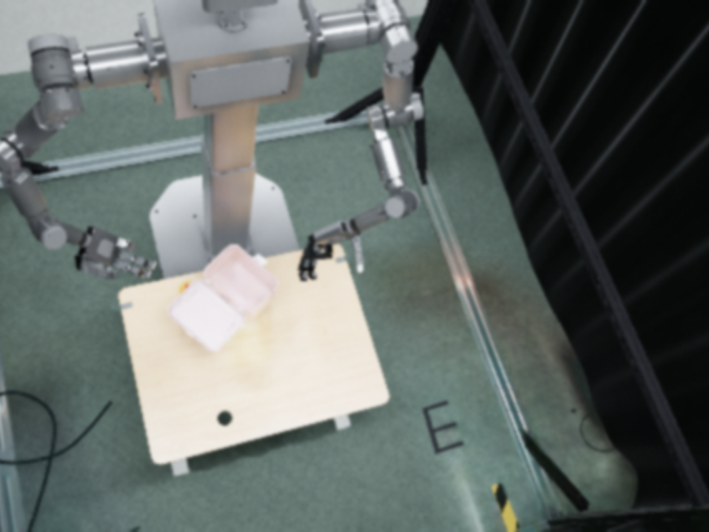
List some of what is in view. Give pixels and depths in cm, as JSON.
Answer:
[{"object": "pink storage box", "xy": [244, 275], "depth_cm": 247.9}]

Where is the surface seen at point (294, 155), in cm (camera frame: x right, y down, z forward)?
(-28.0, -51.6, 334.0)

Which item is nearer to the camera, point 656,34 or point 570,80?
point 656,34

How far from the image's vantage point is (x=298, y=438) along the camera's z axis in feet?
9.438

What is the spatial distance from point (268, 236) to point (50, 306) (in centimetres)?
96.4

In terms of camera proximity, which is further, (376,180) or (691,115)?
(376,180)

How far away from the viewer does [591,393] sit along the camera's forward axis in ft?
10.336

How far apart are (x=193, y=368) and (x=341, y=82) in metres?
1.785

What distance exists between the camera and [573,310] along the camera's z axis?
3.098 meters

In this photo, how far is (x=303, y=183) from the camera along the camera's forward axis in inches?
129.70

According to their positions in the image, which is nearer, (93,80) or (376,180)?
(93,80)

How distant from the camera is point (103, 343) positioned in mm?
2873

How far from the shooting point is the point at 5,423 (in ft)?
8.799

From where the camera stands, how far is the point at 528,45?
2842 mm

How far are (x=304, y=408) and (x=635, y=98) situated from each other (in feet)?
4.762

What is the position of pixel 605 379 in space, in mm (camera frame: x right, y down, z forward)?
(1041, 473, 3007)

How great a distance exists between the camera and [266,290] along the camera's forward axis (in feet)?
8.114

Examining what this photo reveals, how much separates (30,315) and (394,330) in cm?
150.5
